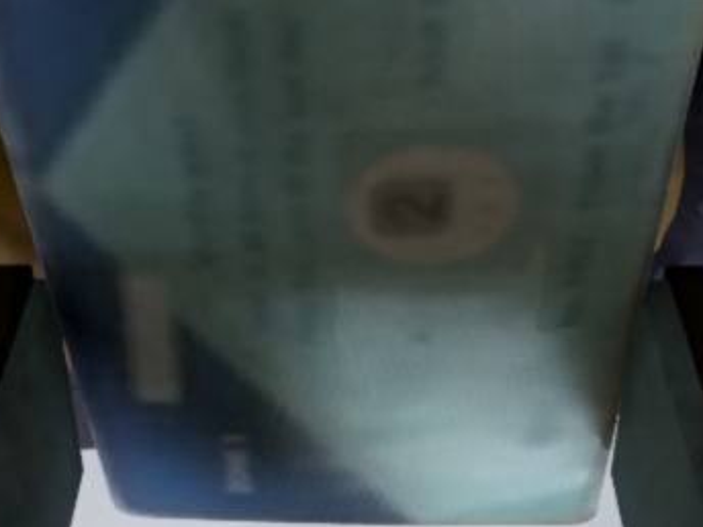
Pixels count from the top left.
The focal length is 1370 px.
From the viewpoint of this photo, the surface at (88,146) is 12.8 centimeters away.
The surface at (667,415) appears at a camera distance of 13.1 centimeters.
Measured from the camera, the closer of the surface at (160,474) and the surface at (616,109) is the surface at (616,109).
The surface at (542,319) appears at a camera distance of 14.6 centimeters.
